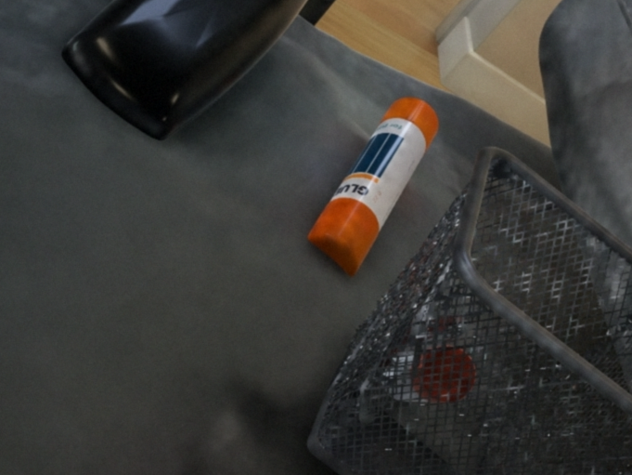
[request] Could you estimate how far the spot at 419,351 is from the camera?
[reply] ~30.1cm
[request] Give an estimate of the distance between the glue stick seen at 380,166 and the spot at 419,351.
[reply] ~16.0cm
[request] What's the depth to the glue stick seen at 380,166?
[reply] ~44.6cm
